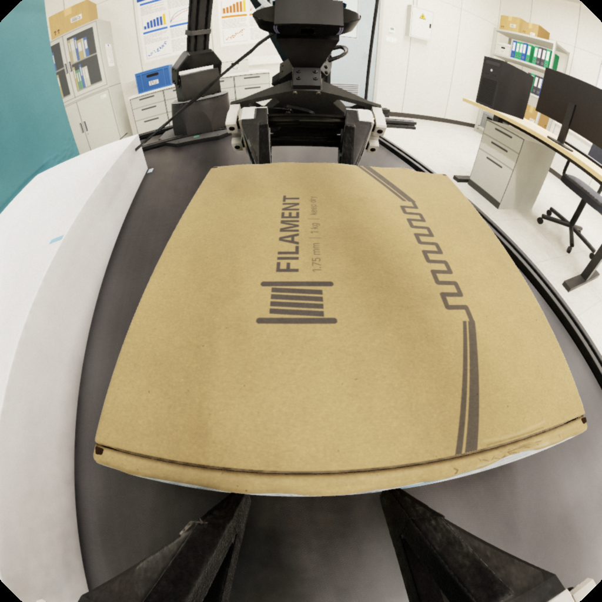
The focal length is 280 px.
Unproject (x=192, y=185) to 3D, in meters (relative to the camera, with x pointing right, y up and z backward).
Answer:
(-0.142, 0.151, -0.331)

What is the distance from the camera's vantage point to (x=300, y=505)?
117 millimetres

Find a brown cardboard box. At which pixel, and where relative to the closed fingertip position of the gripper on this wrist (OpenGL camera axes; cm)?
[378, 267], offset (2.9, 9.5, -3.1)

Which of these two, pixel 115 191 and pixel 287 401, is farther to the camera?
pixel 115 191

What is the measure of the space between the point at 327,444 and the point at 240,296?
6.7cm

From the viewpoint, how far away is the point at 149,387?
8.7cm

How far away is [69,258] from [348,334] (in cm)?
21.0

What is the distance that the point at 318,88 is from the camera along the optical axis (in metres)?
0.21

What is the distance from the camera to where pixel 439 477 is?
69 millimetres

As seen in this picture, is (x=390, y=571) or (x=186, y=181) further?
(x=186, y=181)

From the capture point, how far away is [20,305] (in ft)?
0.38

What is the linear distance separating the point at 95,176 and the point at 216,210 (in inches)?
8.22

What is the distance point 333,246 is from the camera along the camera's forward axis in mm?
135

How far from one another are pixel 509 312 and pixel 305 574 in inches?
6.32

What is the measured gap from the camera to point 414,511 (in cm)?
7.4

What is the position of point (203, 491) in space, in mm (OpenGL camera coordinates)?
(-51, -100, -119)

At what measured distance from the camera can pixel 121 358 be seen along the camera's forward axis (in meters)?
0.09

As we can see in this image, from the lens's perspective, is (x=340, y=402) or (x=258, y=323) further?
(x=258, y=323)
